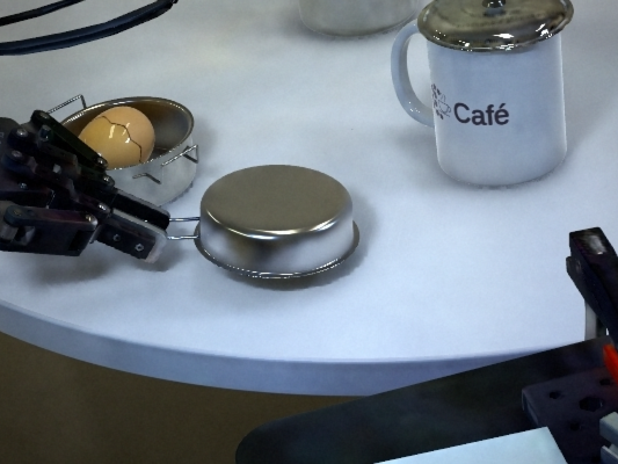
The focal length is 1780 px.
Guess how far pixel (115, 125) is from the lens. Report lengths in centimetres. No need to be exact.
About 115 centimetres
What's the camera depth reading for the white mug at (492, 93)? Report lengths in centimetres. No need to be exact.
About 107 centimetres
Let me know the depth of pixel (502, 210). Report lengths in centimetres. No need to be exact.
About 109 centimetres
What is the true 3D distance from the pan at (286, 231) to the white mug at (492, 93)? Report lengths in centimetres. No need to be exact.
About 16 centimetres
How far away from the viewer does pixel (190, 265) sit? Report lengths in centimetres. No need to be exact.
About 108 centimetres
please estimate depth for the pan at (286, 231)
Report lengths in centimetres. No need to be exact.
About 101 centimetres
Please identify which of pixel (306, 200) and pixel (65, 374) is nearest the camera.
Pixel (306, 200)
